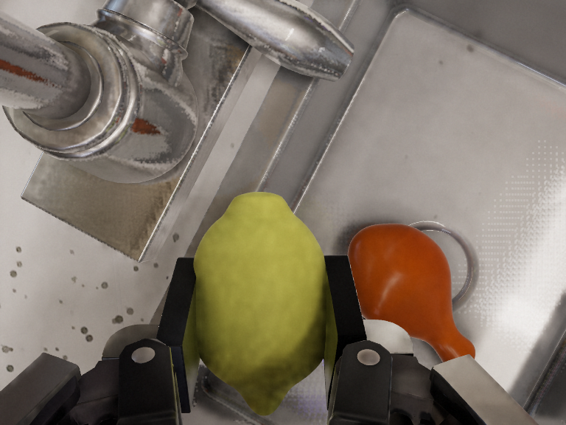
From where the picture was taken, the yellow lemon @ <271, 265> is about 0.151 metres away.
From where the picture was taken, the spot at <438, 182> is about 0.293 metres away.
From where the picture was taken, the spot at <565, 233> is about 0.288 metres away.
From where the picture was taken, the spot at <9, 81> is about 0.126 metres away.
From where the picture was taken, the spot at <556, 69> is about 0.279 metres away.
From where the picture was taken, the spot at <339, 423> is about 0.109 metres away.
